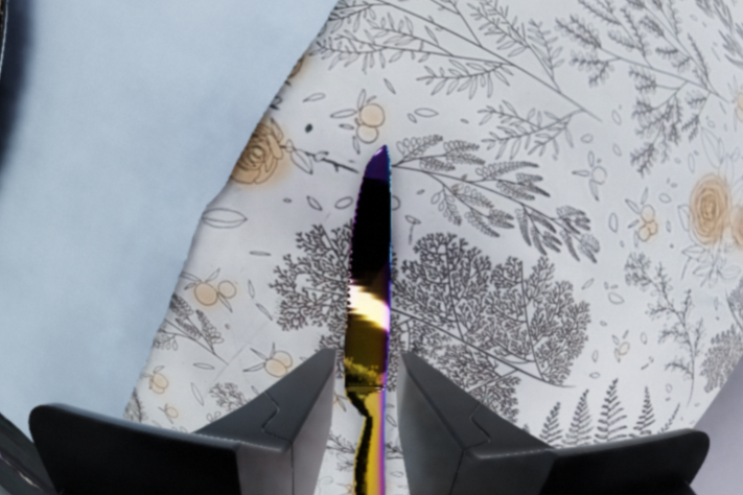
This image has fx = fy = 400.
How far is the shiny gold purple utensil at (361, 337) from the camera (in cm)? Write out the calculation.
Physical size ≈ 2.0 cm
Edges: (345, 337), (389, 339)
Apparent size = sqrt((389 - 345)^2 + (339 - 337)^2) = 44 px
Depth = focal length * physical size / apparent size = 400 * 2.0 / 44 = 18.2 cm
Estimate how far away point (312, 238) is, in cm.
16.8
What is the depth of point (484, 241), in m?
0.17
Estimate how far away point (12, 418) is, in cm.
20.6
